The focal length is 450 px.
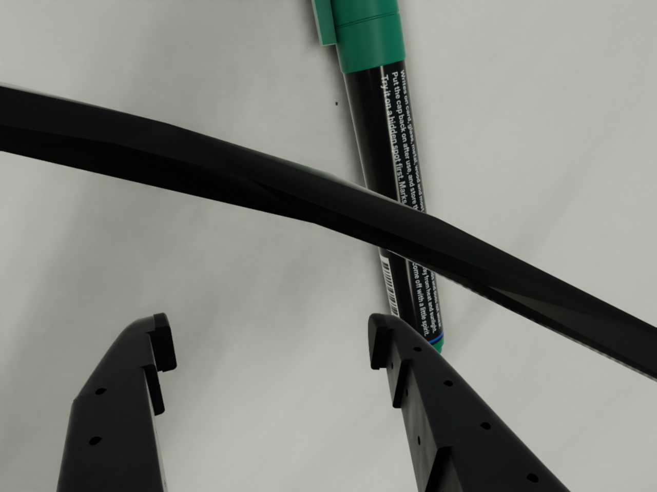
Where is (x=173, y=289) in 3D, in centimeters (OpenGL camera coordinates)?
(-5.0, -1.4, -14.4)

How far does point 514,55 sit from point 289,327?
11.2cm

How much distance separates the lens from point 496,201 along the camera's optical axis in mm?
152

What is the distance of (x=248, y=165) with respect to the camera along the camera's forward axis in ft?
0.13

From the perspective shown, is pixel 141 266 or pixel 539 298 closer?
pixel 539 298

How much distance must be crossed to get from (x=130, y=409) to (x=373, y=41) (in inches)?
3.77

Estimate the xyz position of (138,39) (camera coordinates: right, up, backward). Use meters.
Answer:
(-0.050, 0.054, -0.118)

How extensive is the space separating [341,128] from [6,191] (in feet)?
0.32

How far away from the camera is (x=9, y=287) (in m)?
0.14

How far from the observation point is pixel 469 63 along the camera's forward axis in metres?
0.13

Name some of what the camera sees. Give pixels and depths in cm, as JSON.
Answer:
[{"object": "marker", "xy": [388, 122], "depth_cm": 11.9}]

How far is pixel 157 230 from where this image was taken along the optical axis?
0.14 m

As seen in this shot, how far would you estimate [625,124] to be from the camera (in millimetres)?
149

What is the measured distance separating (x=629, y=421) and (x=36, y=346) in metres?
0.24

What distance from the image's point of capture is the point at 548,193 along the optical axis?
0.15 m

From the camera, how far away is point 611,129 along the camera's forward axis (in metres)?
0.15

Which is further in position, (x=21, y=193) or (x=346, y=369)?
(x=346, y=369)
